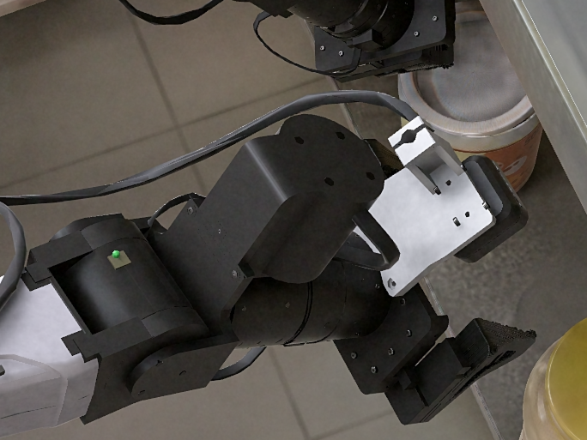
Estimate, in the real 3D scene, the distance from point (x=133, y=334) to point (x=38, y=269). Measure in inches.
Somewhere around 2.1 in.
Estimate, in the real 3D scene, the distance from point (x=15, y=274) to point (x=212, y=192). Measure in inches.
Somewhere around 4.0 in.
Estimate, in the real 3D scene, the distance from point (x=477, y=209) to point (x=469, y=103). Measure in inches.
Somewhere around 21.0 in.
